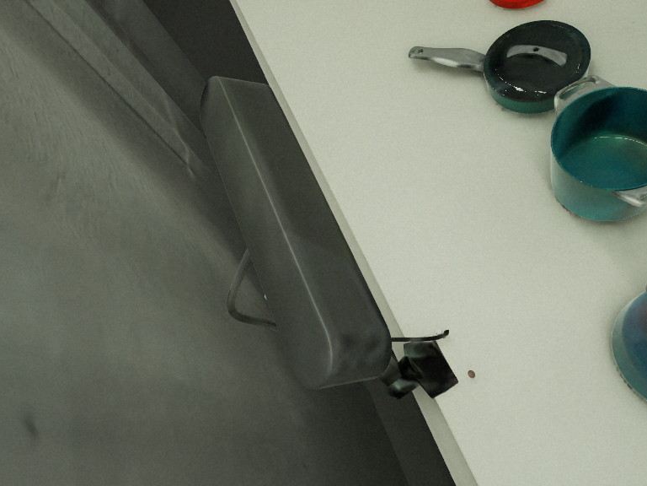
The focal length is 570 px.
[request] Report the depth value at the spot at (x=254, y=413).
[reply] 0.620 m or so.
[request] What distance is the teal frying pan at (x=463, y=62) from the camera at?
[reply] Looks like 0.716 m.
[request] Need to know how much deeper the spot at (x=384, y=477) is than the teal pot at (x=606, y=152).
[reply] The spot at (x=384, y=477) is farther by 0.447 m.
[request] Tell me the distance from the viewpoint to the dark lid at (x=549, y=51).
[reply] I'd estimate 0.660 m.
